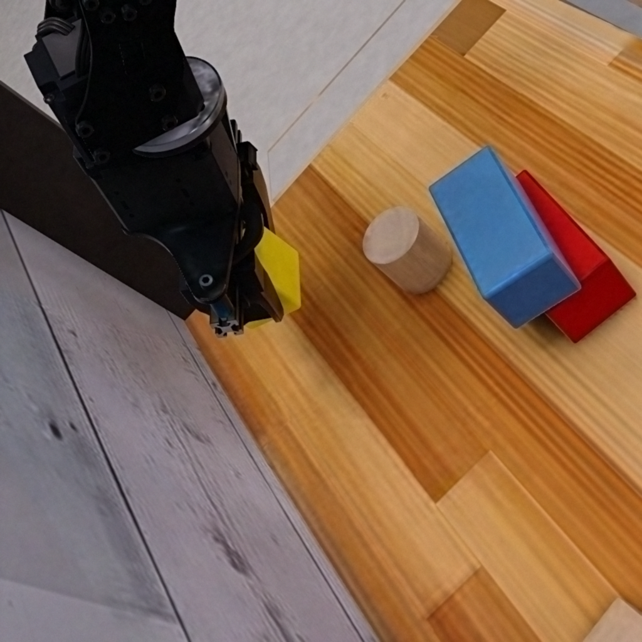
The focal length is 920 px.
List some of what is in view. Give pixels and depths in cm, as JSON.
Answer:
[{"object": "cylinder", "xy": [415, 265], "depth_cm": 39.3}, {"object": "blue block", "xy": [531, 268], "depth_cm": 31.1}]

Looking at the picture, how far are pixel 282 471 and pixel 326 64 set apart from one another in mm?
1110

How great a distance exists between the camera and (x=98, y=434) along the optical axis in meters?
0.31

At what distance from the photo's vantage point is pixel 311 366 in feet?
1.41

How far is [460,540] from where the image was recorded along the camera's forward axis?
13.73 inches

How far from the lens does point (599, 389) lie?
0.34 m

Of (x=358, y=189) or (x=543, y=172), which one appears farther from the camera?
(x=358, y=189)

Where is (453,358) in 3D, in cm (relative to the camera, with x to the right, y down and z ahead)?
(5.6, 1.6, 38.6)

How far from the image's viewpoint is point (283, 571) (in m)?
0.33

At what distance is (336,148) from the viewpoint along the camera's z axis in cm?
48.6

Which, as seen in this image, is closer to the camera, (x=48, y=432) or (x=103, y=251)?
(x=48, y=432)

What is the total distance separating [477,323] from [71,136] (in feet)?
0.60

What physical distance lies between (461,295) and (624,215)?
0.07m

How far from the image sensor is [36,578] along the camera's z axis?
217 millimetres

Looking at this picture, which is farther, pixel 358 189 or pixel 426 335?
pixel 358 189

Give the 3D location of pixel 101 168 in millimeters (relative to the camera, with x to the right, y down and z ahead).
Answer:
(-75, -52, 316)

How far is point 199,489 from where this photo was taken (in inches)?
13.18
